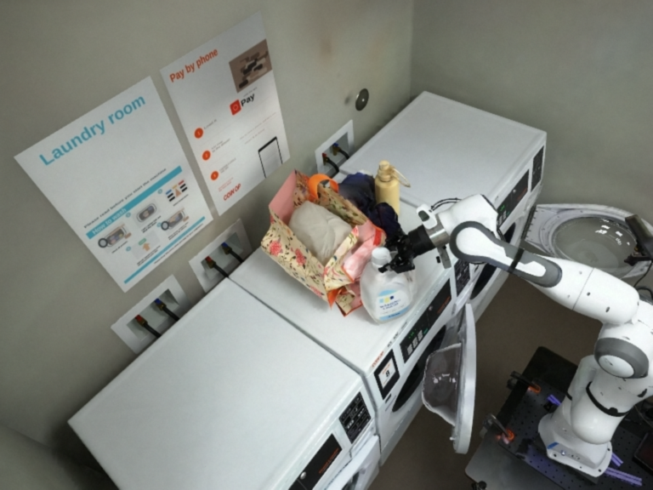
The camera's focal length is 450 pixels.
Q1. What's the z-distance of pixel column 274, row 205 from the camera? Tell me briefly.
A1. Roughly 1.54 metres.

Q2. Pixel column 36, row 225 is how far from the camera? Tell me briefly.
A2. Pixel column 36, row 225 sits about 1.20 metres away.

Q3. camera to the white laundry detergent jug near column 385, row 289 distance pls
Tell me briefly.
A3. Roughly 1.35 metres from the viewpoint.

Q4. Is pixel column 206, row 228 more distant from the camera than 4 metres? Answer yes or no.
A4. No

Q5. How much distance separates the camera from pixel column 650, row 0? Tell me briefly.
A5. About 1.56 metres from the camera.

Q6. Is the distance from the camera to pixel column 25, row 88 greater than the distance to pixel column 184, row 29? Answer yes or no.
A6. No

